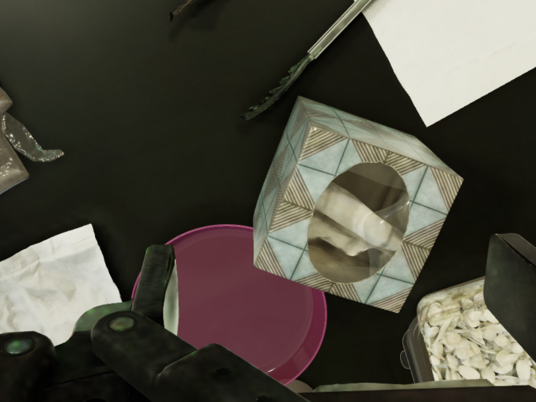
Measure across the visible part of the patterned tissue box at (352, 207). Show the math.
Physical span ≈ 13.5 cm
Edges: (266, 176), (436, 238)
Span in pixels = sqrt((436 - 266)^2 + (238 - 176)^2) = 181 px
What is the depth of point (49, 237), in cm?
56.7
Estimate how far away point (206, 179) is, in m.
0.54
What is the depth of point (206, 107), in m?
0.53
